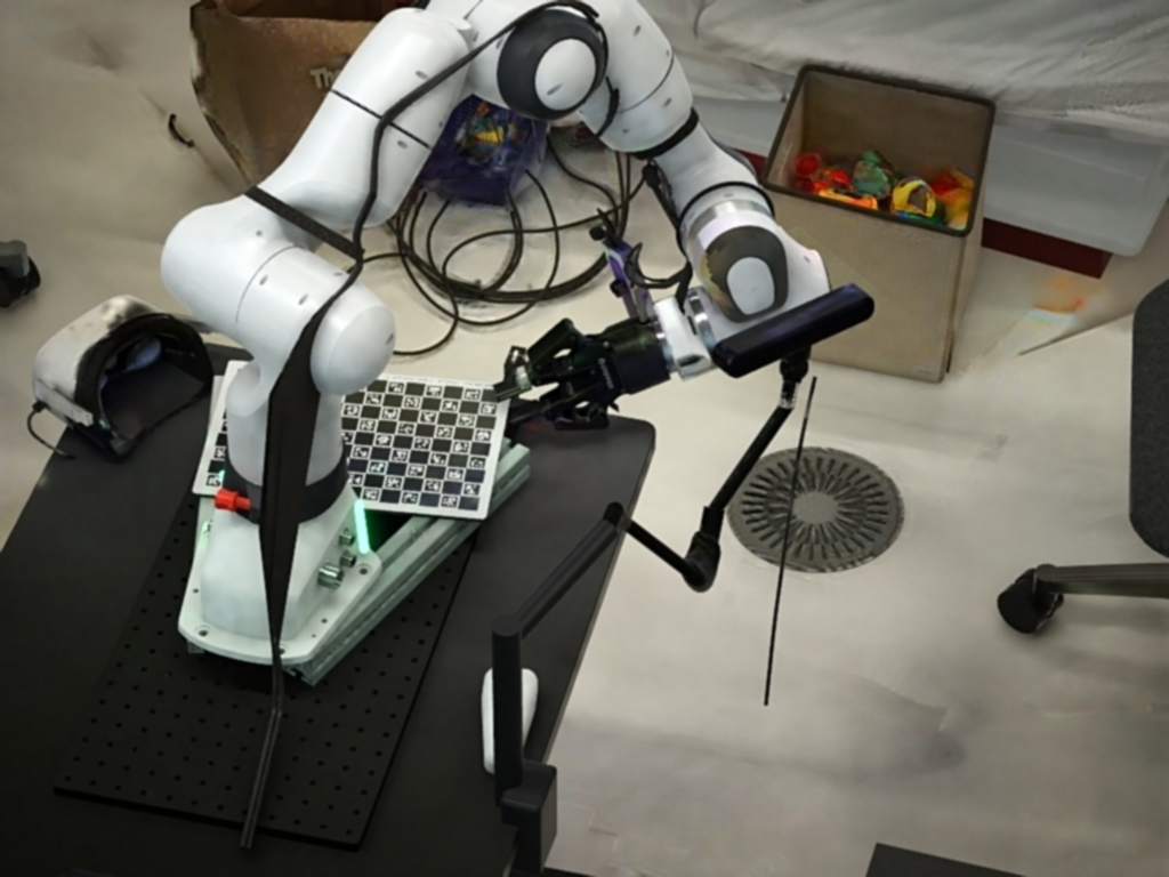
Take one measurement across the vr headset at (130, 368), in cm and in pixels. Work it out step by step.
True size ≈ 13.6 cm
Endpoints: (88, 312), (165, 416)
Size in the image = √((165 - 88)² + (416 - 312)²) = 129 px
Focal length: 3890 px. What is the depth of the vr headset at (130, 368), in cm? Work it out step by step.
Distance from the camera = focal length · true size / size in the image = 3890 · 13.6 / 129 = 410.1 cm
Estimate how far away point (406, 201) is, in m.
5.45
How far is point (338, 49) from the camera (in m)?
5.23
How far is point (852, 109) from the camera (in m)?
5.28
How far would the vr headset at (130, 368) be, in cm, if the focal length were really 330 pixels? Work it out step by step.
Distance from the camera = focal length · true size / size in the image = 330 · 13.6 / 129 = 34.8 cm
